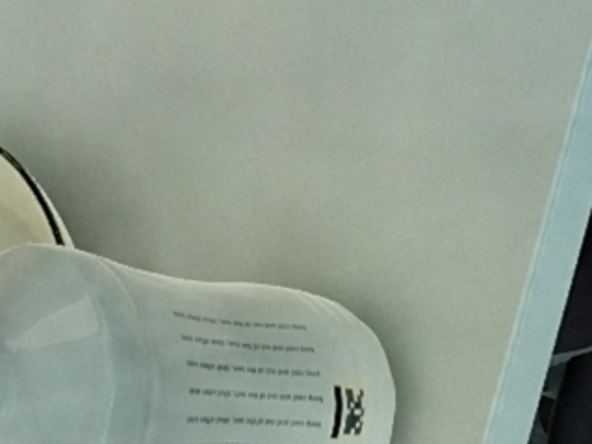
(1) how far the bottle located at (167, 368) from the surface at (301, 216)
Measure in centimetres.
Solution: 11.4 cm.
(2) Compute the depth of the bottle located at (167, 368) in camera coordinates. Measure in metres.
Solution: 0.250 m.
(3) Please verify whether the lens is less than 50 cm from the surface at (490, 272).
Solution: Yes.
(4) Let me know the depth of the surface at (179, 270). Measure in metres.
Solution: 0.383 m.
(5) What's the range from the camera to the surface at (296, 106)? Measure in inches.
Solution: 14.3 in.
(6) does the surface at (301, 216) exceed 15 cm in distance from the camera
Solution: Yes.
